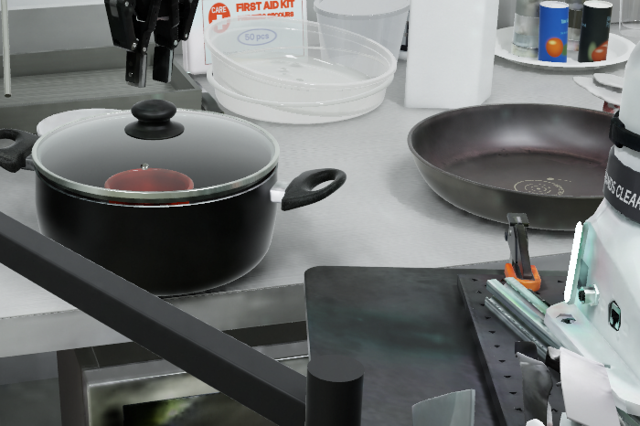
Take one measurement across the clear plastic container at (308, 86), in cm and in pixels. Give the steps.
Physical span ≈ 24.4 cm
Edges: (212, 63), (392, 80)
Span in pixels = √((392 - 212)² + (80 - 63)²) = 181 px
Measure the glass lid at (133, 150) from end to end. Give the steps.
Physical span ≈ 24.5 cm
Edges: (32, 150), (279, 150)
Span in pixels = 279 - 32 = 247 px
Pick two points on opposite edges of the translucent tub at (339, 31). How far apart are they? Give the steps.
Physical span ≈ 11.3 cm
Edges: (323, 40), (402, 38)
Span in pixels = √((402 - 323)² + (40 - 38)²) = 79 px
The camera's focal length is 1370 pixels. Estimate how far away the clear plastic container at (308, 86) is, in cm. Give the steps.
Distance from the camera = focal length × physical span / span in pixels = 1370 × 24.4 / 181 = 184.7 cm
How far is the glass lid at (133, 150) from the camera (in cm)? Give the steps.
Distance from the camera = focal length × physical span / span in pixels = 1370 × 24.5 / 247 = 135.9 cm
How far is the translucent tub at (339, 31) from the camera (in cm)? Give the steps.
Distance from the camera = focal length × physical span / span in pixels = 1370 × 11.3 / 79 = 196.0 cm
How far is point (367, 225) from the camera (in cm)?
148.2
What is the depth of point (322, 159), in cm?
167.0
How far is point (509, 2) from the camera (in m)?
2.18
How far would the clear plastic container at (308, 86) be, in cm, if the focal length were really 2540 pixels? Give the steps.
Distance from the camera = focal length × physical span / span in pixels = 2540 × 24.4 / 181 = 342.4 cm
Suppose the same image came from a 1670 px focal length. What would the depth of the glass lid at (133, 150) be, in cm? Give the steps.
Distance from the camera = focal length × physical span / span in pixels = 1670 × 24.5 / 247 = 165.6 cm
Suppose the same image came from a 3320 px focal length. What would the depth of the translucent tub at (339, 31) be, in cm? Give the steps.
Distance from the camera = focal length × physical span / span in pixels = 3320 × 11.3 / 79 = 474.9 cm
